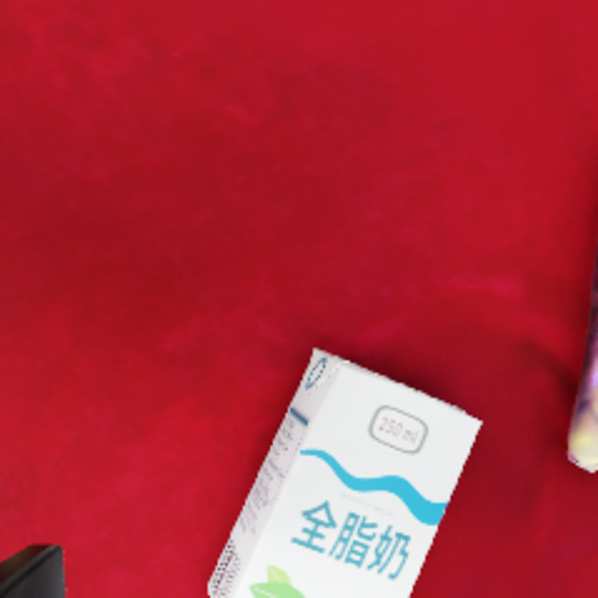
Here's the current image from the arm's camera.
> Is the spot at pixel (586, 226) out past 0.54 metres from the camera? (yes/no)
no
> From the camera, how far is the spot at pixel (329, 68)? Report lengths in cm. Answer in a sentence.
Along the camera's viewing axis, the spot at pixel (329, 68) is 32.2 centimetres out.
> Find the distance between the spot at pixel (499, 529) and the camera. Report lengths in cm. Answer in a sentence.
The camera is separated from the spot at pixel (499, 529) by 35.8 centimetres.
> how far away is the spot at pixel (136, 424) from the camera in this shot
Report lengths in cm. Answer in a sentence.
The spot at pixel (136, 424) is at a depth of 31.3 centimetres.
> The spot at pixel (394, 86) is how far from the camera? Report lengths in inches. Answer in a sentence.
The range from the camera to the spot at pixel (394, 86) is 13.0 inches.
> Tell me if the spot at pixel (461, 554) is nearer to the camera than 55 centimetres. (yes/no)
yes
